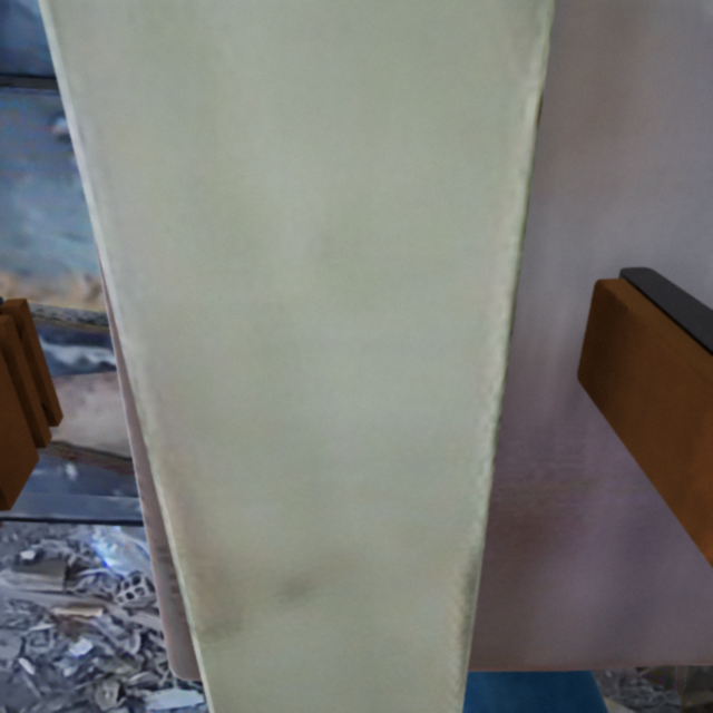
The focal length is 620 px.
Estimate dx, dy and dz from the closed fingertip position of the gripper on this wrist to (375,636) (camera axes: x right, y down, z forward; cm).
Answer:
(0.6, 3.7, 0.4)

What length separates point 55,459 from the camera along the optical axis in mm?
289

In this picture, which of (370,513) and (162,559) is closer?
(370,513)

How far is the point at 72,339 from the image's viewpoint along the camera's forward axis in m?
0.26

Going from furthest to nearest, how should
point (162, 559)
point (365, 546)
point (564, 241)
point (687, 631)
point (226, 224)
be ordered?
point (687, 631), point (162, 559), point (564, 241), point (365, 546), point (226, 224)

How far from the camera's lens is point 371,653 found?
8.0cm

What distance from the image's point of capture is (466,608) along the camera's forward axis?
0.254 feet

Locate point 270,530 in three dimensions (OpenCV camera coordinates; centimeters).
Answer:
(-0.9, 1.9, 6.8)

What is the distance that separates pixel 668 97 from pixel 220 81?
0.06m

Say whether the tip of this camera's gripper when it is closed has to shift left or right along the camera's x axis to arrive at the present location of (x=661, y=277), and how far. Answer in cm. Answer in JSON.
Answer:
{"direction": "right", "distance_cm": 3.9}

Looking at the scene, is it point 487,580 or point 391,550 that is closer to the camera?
point 391,550

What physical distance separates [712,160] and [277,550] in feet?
0.26

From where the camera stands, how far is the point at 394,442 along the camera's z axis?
0.06 m

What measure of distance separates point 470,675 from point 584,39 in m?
0.48

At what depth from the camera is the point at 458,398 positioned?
61 millimetres

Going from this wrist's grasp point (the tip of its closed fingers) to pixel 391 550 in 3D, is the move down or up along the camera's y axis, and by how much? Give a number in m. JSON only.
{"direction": "down", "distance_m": 0.024}

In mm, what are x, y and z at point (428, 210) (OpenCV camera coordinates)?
(6, -12, 51)

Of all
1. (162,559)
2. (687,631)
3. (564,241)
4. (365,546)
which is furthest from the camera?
(687,631)

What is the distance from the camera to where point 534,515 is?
11.8cm

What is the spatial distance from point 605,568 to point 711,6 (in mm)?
102

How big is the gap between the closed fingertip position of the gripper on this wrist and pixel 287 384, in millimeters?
17

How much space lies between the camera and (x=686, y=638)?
142 mm

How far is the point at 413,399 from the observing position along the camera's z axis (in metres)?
0.06

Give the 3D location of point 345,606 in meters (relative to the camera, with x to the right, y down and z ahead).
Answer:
(-0.001, 0.031, 0.075)

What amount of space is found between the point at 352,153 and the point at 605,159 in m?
0.05

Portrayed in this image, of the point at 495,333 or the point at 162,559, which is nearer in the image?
the point at 495,333
